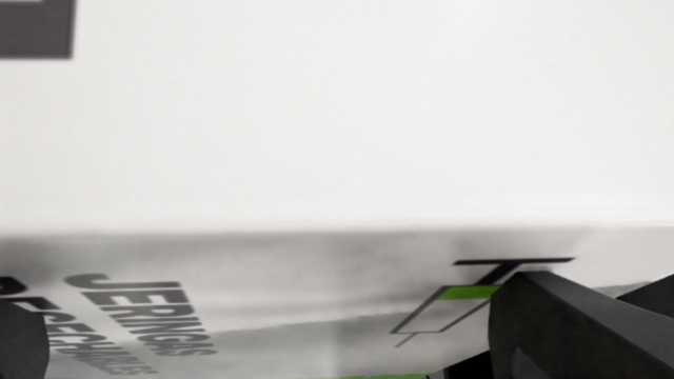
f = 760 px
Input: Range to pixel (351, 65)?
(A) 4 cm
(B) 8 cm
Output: (B) 8 cm
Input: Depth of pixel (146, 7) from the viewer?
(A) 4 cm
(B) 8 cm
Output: (B) 8 cm
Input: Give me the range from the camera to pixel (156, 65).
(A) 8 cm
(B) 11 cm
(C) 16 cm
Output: (A) 8 cm
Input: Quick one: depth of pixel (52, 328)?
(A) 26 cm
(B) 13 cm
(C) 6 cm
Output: (B) 13 cm
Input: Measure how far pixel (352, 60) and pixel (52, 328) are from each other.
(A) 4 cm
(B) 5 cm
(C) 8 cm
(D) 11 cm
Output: (C) 8 cm
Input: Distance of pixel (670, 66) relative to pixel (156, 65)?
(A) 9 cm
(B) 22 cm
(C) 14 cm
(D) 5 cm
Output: (D) 5 cm
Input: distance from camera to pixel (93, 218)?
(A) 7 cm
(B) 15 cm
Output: (A) 7 cm
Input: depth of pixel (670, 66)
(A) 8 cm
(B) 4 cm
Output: (A) 8 cm
